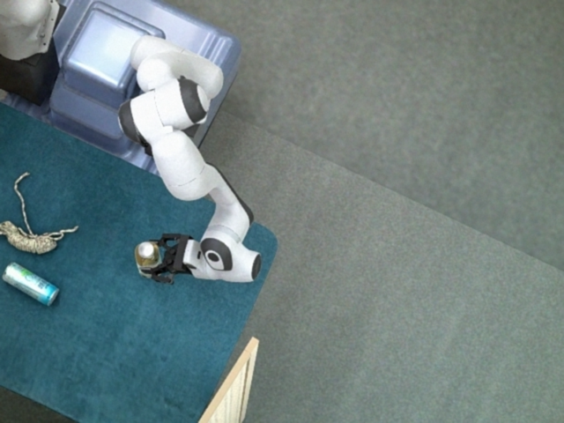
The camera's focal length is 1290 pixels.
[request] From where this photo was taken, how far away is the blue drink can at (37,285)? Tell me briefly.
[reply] Maybe 3.5 m.
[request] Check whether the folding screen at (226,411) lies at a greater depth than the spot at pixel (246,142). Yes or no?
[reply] No.
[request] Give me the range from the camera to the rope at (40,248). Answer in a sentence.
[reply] It's roughly 3.6 m from the lens.
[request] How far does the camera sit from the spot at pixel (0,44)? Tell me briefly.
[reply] Somewhere near 3.7 m.
